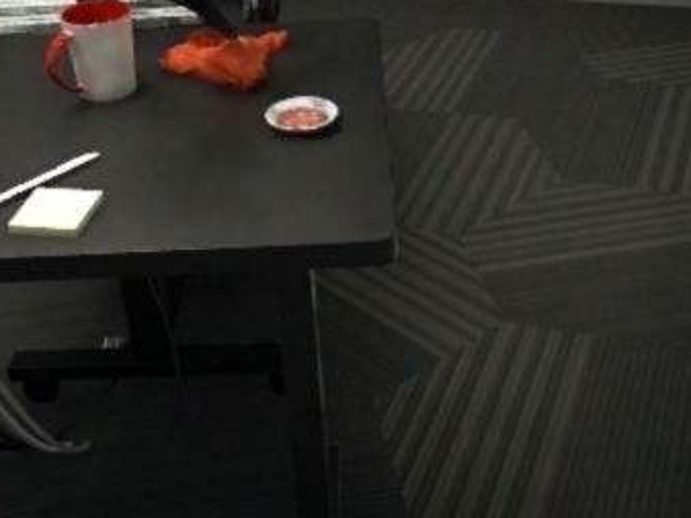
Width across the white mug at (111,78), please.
0.11 meters
